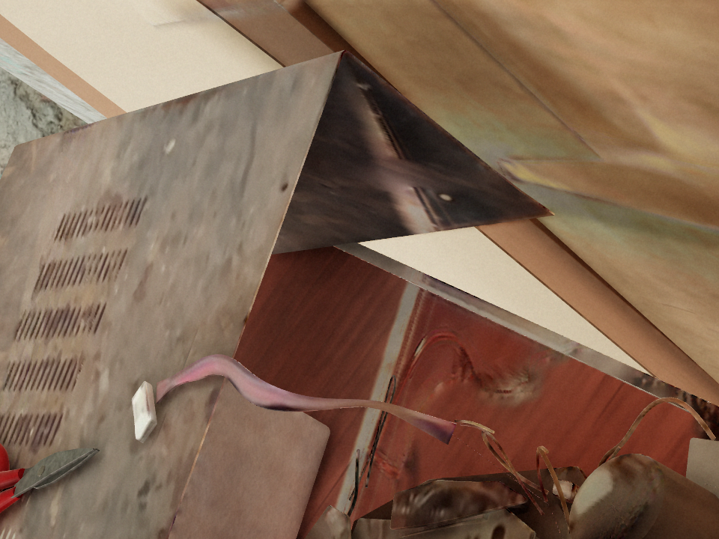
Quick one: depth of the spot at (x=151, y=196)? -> Roughly 704 mm
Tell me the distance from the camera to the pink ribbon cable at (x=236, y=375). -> Roughly 569 mm
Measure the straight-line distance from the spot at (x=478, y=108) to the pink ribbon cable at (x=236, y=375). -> Roughly 282 mm
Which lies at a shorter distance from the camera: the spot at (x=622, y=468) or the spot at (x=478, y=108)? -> The spot at (x=622, y=468)
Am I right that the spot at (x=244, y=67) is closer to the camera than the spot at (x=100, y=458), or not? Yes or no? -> No
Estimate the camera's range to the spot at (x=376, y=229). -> Roughly 792 mm
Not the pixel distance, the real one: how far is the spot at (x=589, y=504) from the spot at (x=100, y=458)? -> Roughly 220 mm
